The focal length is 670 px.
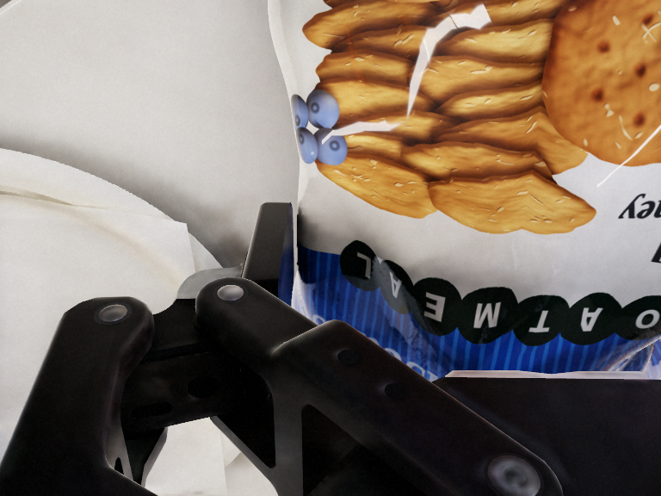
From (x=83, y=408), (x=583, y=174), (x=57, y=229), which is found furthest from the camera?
(x=57, y=229)

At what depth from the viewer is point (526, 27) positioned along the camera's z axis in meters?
0.106

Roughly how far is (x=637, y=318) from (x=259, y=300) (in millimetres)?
72

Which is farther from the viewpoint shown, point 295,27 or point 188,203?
point 188,203

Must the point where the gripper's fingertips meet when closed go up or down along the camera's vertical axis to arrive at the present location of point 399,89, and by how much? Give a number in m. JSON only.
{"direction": "up", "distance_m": 0.020}

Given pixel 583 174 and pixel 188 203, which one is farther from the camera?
pixel 188 203

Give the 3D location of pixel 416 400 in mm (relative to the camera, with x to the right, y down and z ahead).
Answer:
(11, 19, 83)

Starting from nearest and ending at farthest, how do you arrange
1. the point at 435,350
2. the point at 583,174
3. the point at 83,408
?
1. the point at 83,408
2. the point at 583,174
3. the point at 435,350

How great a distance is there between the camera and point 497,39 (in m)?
0.107

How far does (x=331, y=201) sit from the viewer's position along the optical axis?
0.137 m

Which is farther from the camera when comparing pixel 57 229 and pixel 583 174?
pixel 57 229

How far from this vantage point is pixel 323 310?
15.6 cm

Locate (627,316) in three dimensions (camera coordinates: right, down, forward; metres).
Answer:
(0.056, 0.013, 0.126)

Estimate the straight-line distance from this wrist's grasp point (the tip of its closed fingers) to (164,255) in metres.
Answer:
0.079

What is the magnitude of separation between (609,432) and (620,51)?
6.0 cm

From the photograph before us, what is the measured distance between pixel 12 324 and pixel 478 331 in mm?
149

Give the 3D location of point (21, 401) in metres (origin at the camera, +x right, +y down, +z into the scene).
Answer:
(-0.104, 0.052, 0.225)

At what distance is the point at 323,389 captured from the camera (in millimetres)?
87

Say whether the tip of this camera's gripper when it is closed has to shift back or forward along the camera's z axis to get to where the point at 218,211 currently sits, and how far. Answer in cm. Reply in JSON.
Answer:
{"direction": "forward", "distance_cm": 2.0}

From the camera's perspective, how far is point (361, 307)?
0.485ft

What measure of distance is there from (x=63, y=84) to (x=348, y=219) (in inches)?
3.37

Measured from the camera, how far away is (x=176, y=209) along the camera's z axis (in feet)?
0.621

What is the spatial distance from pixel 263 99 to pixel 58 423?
0.348 ft

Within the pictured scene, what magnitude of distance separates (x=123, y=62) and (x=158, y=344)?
8.7 centimetres

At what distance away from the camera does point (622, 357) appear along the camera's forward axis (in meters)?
0.134

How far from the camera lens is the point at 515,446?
76 mm

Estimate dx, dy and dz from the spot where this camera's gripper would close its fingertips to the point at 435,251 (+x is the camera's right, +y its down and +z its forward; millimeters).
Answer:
(-13, 9, -43)
